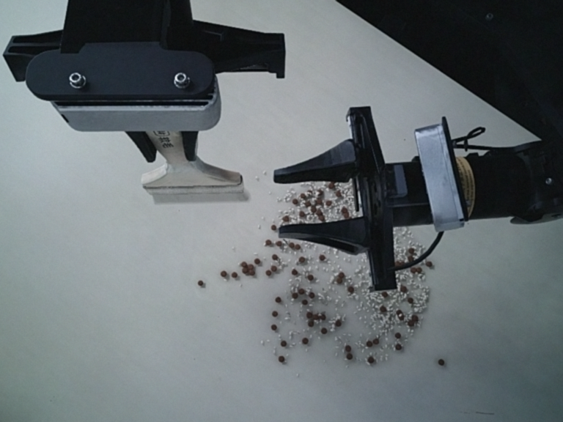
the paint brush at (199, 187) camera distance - 45 centimeters
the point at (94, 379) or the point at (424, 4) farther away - The point at (424, 4)
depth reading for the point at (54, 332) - 59 centimeters
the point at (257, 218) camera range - 62 centimeters
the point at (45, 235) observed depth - 60 centimeters
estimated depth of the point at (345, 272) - 61 centimeters
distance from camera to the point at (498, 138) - 64 centimeters
